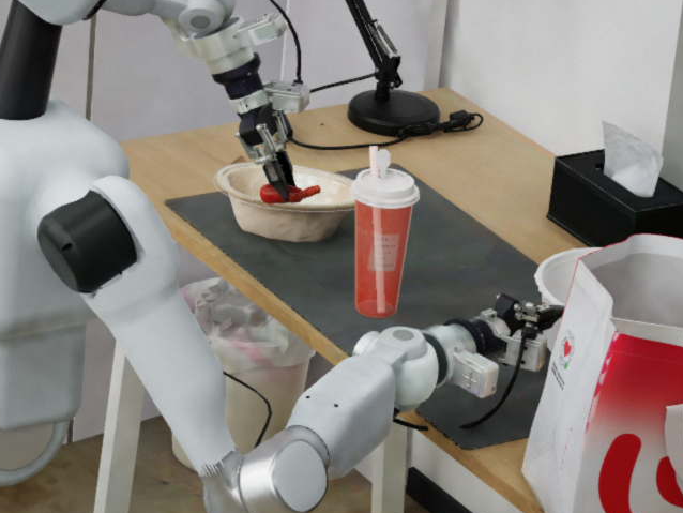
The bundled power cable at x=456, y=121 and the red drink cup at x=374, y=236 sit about 0.70 m from each other.
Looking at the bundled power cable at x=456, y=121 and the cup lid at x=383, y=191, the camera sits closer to the cup lid.
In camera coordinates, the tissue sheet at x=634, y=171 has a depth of 4.43 m.
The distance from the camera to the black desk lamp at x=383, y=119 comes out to 4.76 m.
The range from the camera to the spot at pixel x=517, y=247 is 4.44 m.
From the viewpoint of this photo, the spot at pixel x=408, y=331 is 3.82 m away.
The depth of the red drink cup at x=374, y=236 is 4.13 m.
